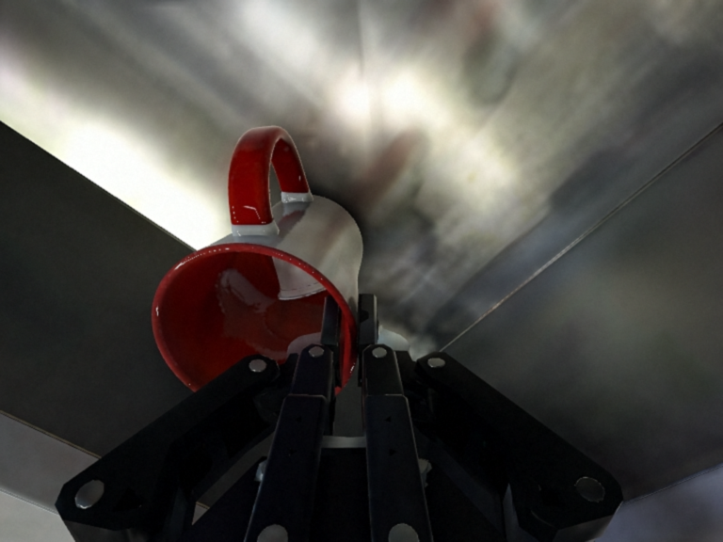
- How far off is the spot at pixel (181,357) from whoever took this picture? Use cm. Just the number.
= 15.5
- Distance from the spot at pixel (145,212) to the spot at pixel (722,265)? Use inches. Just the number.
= 13.2
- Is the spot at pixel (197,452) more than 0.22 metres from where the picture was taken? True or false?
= False
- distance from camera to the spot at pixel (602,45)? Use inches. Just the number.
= 7.1
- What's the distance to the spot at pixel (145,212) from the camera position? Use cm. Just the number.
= 24.7
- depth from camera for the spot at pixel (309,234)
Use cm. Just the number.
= 15.6
